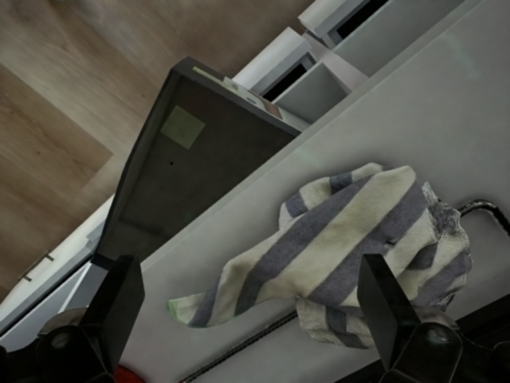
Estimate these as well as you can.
The z-distance from the camera to the striped towel at (363, 208) is 0.282 m.
Measured across, the note at (182, 128) comes to 0.049 m.
The note at (182, 128) appears at a camera distance of 0.522 m.
